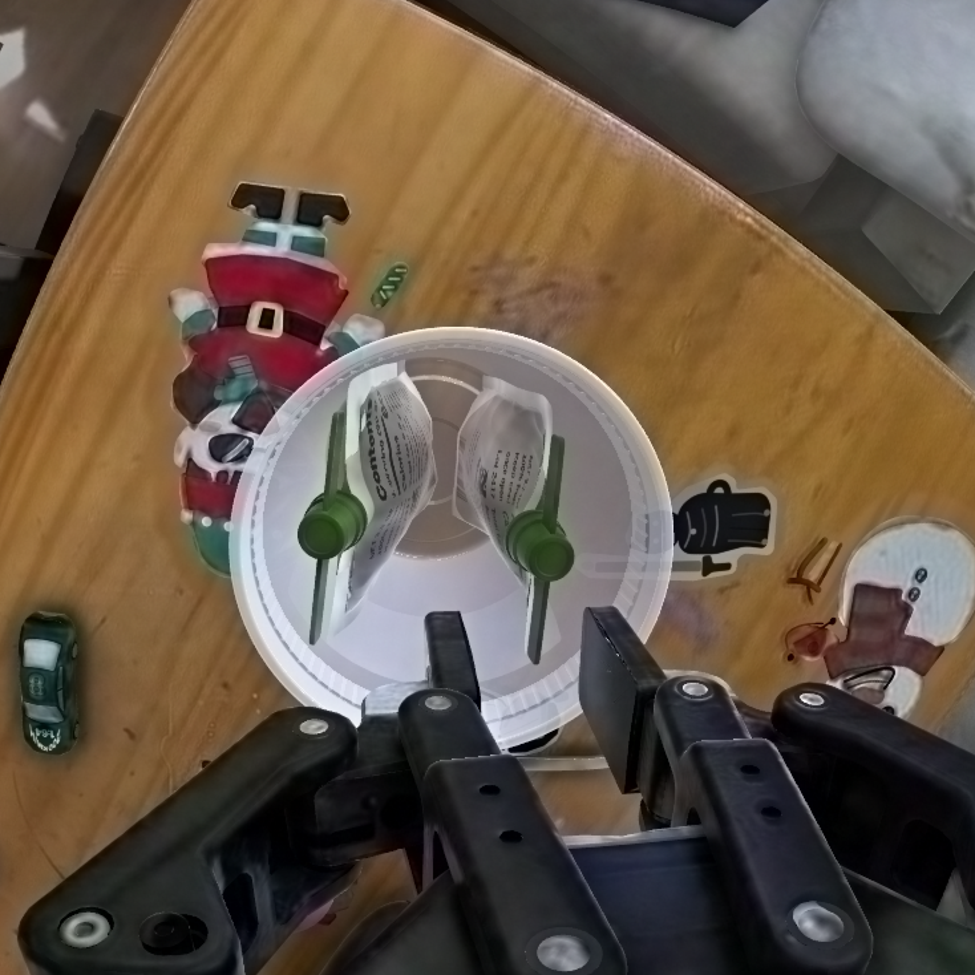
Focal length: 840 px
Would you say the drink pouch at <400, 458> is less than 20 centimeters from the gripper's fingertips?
yes
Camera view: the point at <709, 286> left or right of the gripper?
Right, that's it.
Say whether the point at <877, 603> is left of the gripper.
no
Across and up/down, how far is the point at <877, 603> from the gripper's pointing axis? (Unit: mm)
Aligning the claw with the point at <877, 603> in the tool frame takes 220 millimeters right and 64 millimeters down.
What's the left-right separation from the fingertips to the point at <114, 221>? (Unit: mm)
136 millimeters left, approximately.
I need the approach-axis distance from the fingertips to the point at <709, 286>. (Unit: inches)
Roughly 7.4 inches.
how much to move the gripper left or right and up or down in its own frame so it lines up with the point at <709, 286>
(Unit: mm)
Move the gripper 113 millimeters right and 80 millimeters up.
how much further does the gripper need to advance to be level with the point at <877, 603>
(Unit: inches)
Close to 7.2 inches.
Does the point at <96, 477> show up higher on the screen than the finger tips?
Yes.
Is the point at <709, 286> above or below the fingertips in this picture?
In the picture, the point at <709, 286> is above the fingertips.
